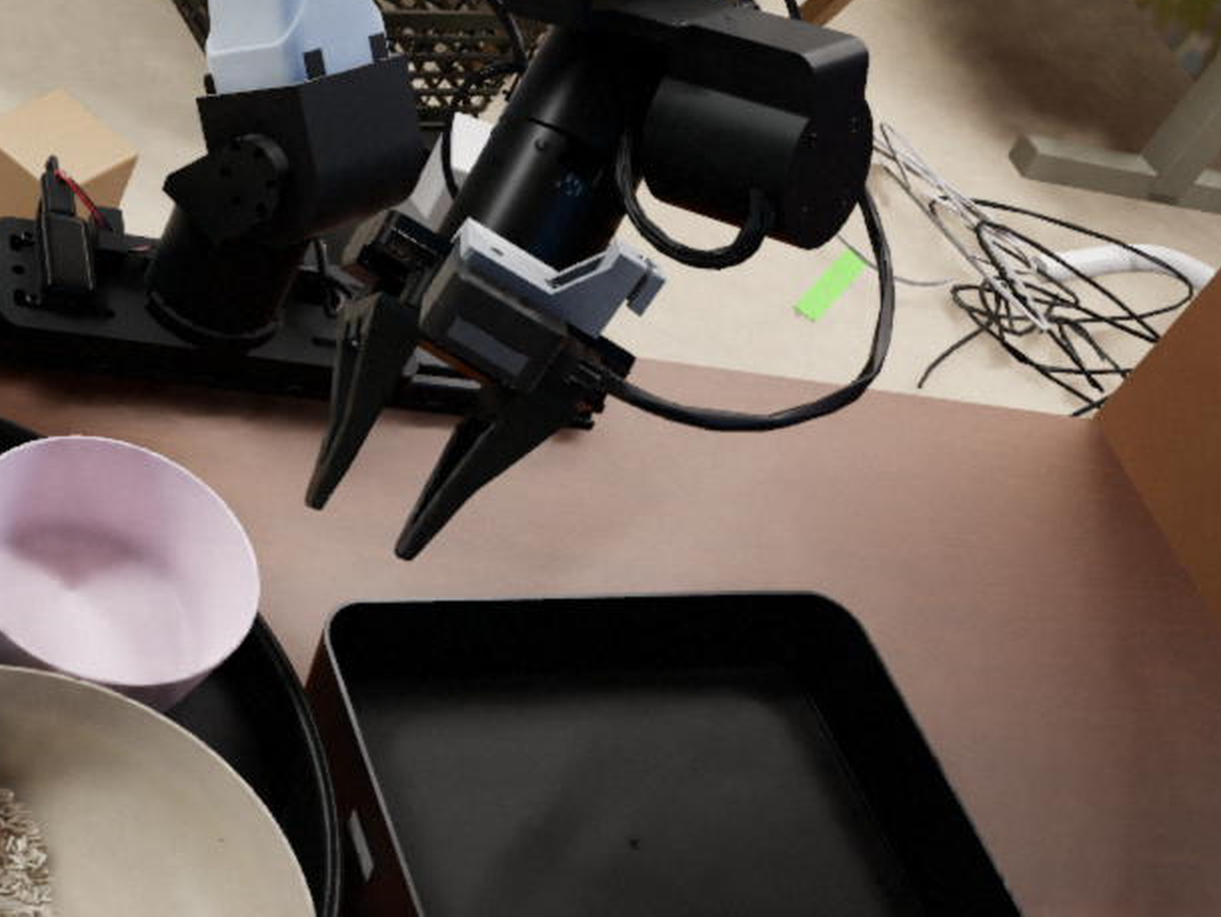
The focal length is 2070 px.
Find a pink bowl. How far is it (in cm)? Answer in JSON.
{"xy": [157, 567], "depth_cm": 84.2}
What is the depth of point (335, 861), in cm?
75.2
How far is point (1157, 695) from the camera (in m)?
1.03
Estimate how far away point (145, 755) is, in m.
0.74
